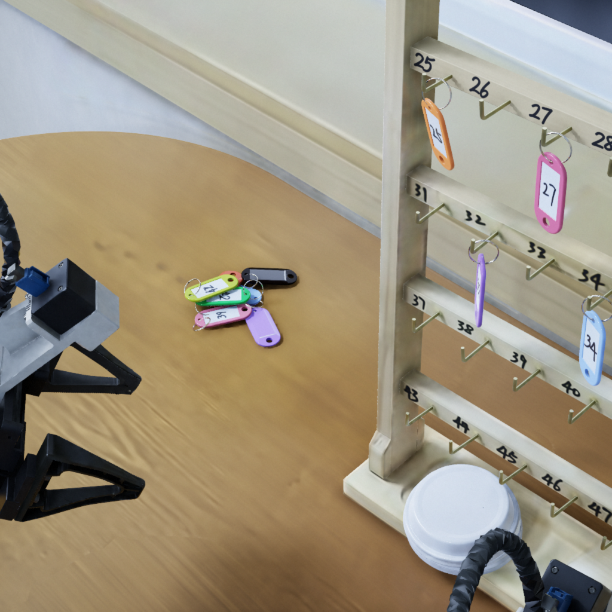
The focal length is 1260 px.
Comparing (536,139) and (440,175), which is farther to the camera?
(536,139)

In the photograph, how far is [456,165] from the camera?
110.3 centimetres

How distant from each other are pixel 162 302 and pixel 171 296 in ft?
0.038

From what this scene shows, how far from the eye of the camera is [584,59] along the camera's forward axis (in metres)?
1.172

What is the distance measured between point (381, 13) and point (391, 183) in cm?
59.3

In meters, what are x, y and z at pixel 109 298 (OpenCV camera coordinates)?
(-0.119, -0.004, 0.762)

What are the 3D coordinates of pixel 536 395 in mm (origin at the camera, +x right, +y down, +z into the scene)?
(185, 72, 1017)

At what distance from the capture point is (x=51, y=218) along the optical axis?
121.2 cm

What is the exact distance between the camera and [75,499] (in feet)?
2.578

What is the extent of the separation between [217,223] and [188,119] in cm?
20.5

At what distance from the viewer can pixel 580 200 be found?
3.478ft

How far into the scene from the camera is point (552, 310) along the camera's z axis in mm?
1039

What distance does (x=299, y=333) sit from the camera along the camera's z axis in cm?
108.0

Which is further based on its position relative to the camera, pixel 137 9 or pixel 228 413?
pixel 137 9

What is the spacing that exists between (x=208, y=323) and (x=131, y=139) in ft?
1.030

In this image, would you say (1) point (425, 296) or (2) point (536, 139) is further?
(2) point (536, 139)

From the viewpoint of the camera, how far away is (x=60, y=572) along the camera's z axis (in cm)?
89.7

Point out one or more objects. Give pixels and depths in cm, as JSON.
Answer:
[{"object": "orange tag", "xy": [443, 140], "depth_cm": 70.4}, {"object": "purple tag", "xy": [479, 302], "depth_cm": 74.0}, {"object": "pink tag", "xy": [553, 179], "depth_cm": 65.9}, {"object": "green tag", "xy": [240, 298], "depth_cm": 110.1}, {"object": "blue tag", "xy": [595, 361], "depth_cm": 70.3}, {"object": "wooden key rack", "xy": [397, 446], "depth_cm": 92.5}]
